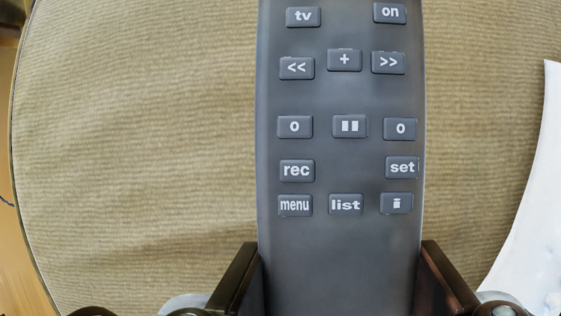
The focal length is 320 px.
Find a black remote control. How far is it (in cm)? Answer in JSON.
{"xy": [316, 244], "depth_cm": 8.1}
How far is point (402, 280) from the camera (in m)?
0.082
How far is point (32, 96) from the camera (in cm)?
17.6
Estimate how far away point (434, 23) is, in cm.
20.6
